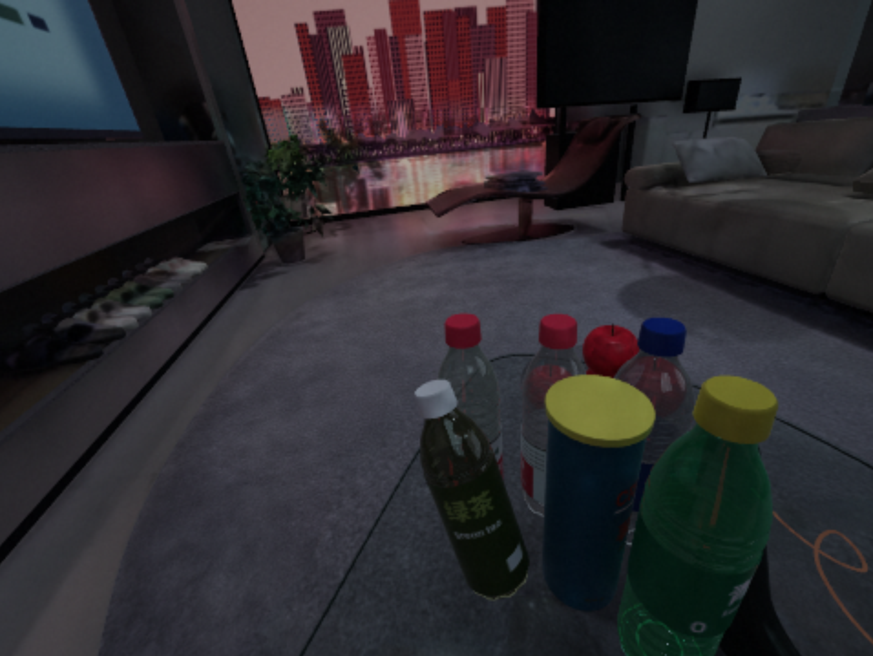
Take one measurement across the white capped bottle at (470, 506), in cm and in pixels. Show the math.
Real size ≈ 6.0 cm
Opposite edges: (440, 517), (507, 494)
Size in the image = √((507 − 440)² + (517 − 494)²) = 71 px
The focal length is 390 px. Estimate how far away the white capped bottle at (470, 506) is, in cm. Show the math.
Distance = focal length × real size / size in the image = 390 × 6.0 / 71 = 33.0 cm
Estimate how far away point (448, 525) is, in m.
0.322
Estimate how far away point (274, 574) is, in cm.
77.3
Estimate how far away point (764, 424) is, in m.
0.181
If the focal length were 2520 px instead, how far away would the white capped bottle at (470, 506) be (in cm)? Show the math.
Distance = focal length × real size / size in the image = 2520 × 6.0 / 71 = 213.0 cm
